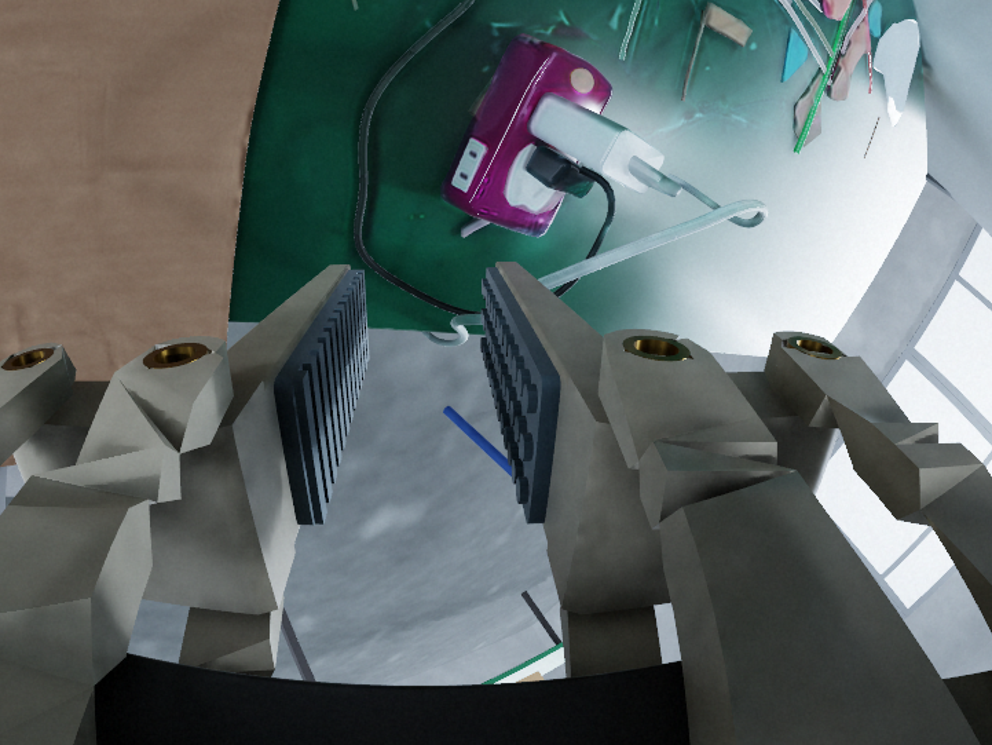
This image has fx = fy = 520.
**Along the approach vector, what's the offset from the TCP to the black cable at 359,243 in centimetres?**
18 cm

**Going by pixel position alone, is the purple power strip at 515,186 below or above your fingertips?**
above

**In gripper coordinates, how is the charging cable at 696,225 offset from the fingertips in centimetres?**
right: 11 cm; up: 1 cm; forward: 9 cm

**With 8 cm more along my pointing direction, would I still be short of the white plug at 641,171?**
yes

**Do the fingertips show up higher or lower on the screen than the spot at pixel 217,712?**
higher

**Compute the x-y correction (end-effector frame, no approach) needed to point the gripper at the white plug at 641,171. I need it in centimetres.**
right: 10 cm; up: 3 cm

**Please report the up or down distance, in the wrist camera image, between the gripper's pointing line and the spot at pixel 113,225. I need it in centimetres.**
up: 1 cm

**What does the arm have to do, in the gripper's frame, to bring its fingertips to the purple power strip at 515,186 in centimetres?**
right: 5 cm; up: 2 cm; forward: 18 cm

